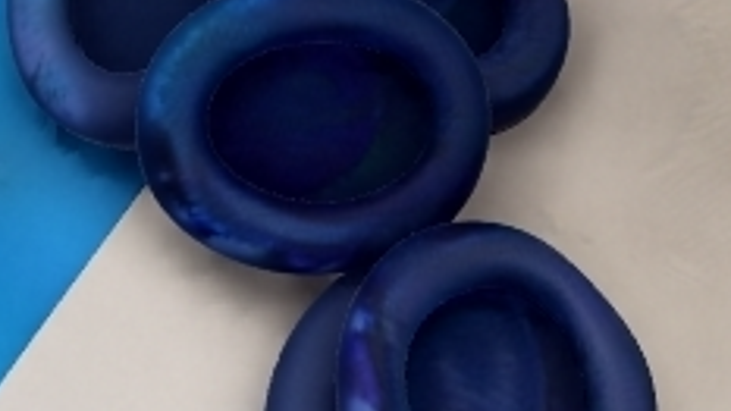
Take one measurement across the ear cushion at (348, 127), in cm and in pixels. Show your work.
Actual span ≈ 9.6 cm
Edge pixels: (135, 127), (488, 127)
Span in pixels = 488 − 135 = 353 px
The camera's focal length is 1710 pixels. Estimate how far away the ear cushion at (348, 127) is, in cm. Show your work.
Distance from the camera = focal length × actual span / span in pixels = 1710 × 9.6 / 353 = 46.5 cm
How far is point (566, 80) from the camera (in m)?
0.532
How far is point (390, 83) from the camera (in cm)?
49.0
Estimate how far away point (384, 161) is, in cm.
48.6
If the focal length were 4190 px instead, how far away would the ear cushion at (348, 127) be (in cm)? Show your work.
Distance from the camera = focal length × actual span / span in pixels = 4190 × 9.6 / 353 = 113.9 cm
